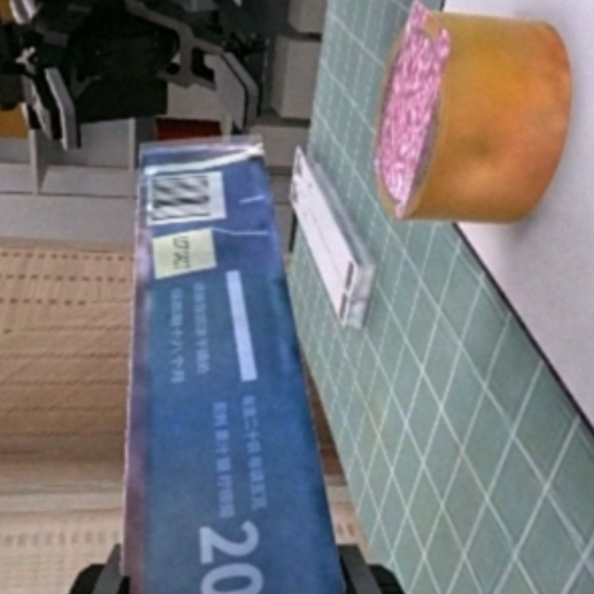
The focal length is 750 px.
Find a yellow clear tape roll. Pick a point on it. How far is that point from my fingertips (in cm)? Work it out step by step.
Where the fingertips would meet: pixel (236, 589), depth ≈ 17.8 cm
Yellow clear tape roll: pixel (512, 106), depth ≈ 31.5 cm
Ahead = object depth - fingertip depth = 31.5 - 17.8 = 13.7 cm
Right of the fingertips ≈ 11.5 cm
Down from the fingertips ≈ -16.0 cm
Straight-line distance = sqrt(ahead^2 + right^2 + down^2) = sqrt(13.7^2 + 11.5^2 + (-16.0)^2) = 24.0 cm
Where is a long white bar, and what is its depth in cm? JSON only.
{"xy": [336, 229], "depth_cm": 64.6}
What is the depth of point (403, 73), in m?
0.362
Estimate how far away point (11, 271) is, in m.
0.990
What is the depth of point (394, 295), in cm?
55.4
